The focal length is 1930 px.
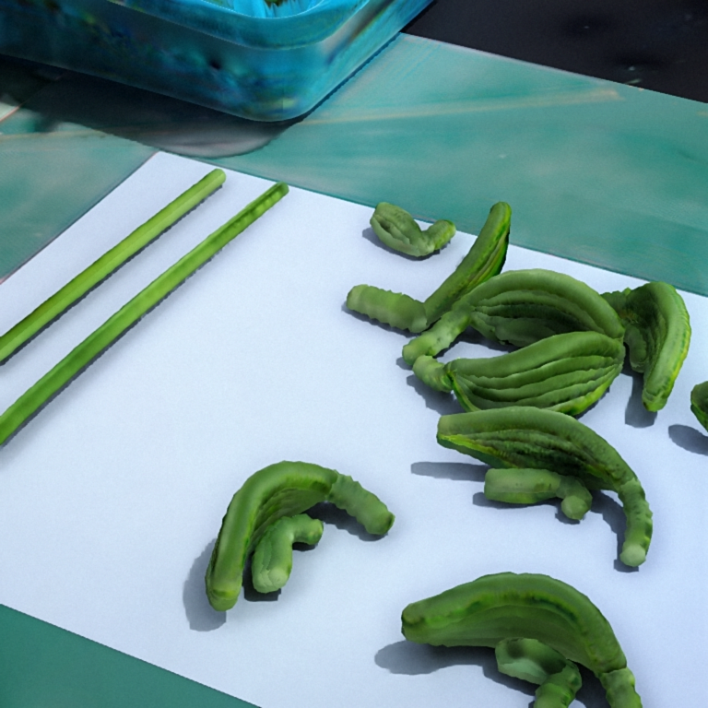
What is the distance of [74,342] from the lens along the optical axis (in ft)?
1.94

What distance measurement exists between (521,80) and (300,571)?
0.28 meters

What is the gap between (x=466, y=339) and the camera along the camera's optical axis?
589 millimetres

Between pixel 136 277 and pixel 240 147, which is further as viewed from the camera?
pixel 240 147

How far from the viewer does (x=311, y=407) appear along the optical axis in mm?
564

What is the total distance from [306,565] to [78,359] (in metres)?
0.11

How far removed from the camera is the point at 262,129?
695 mm

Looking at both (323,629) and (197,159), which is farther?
(197,159)

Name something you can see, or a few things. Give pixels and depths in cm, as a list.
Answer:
- curled green vegetable (451, 615): 46.6 cm
- long green rod (66, 296): 60.1 cm

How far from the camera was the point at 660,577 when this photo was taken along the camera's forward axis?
19.81 inches

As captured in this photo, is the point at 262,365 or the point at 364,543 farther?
the point at 262,365

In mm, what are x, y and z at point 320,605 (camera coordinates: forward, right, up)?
(498, -9, -65)

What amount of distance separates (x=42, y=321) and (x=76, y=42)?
6.23 inches

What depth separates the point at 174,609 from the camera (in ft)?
1.63

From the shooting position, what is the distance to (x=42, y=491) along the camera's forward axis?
537 millimetres

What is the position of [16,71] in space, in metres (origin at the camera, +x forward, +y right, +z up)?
(0.736, -0.129, 0.108)

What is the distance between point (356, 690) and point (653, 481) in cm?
11.2

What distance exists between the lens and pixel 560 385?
1.794 feet
